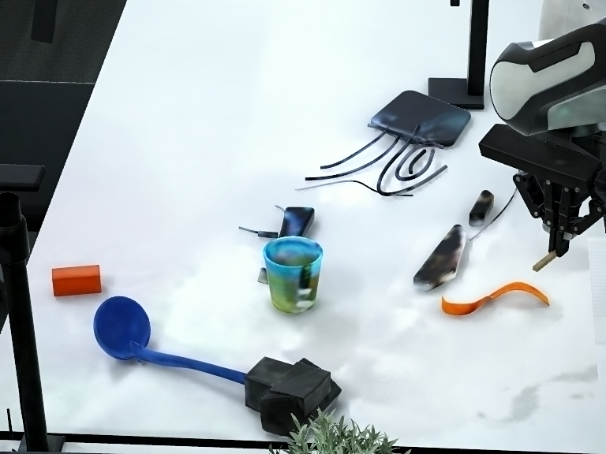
depth to the cup at (294, 276): 2.03 m.
nearest to cam (the small black block at (475, 213)|the potted plant at (324, 434)): The potted plant.
spatial distance the blue ladle at (129, 322) to the small black block at (475, 213): 0.51 m.
the blue ladle at (129, 322) camera range: 2.01 m.
distance between the cup at (294, 276) and the potted plant at (324, 434): 0.42 m.
camera range to the spot at (267, 362): 1.91 m.
